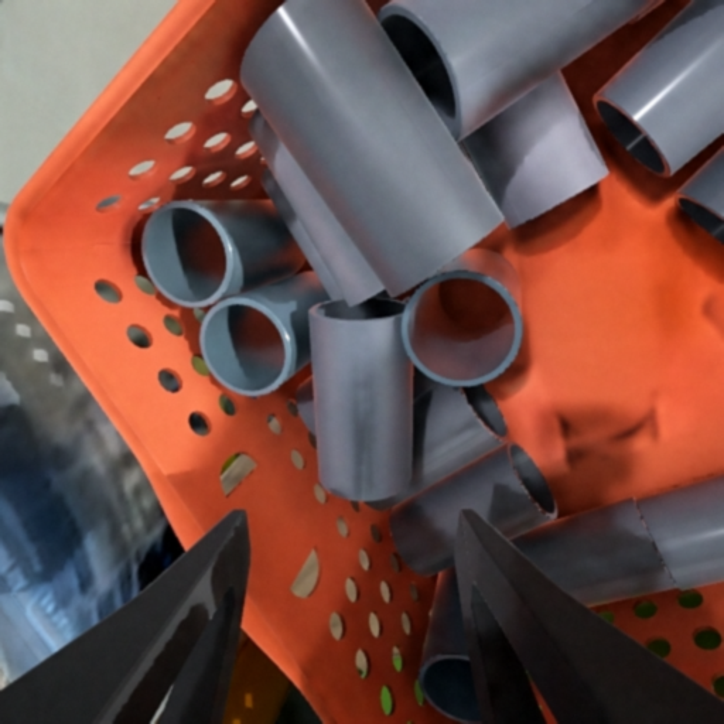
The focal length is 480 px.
**Give me the range from the camera to the surface at (624,610).**
17.2 centimetres.

**Give me the range from the camera to the grey short pipe seen at (358,431).**
13.6 centimetres.

**Give me the range from the camera to the surface at (395,563).**
22.6 centimetres.

**Give me the range from the camera to the surface at (108,27).**
41.5 centimetres.

**Give me the range from the camera to the surface at (538,47).**
9.7 centimetres.

**Give me the range from the camera to the surface at (287,683).**
28.8 centimetres.

**Taking depth into account, what's the distance between the surface at (538,47) and the grey short pipe seen at (358,431)?**
10.0 centimetres.

**Could you estimate how far the surface at (716,201) is from the camera?**
12.2 centimetres.

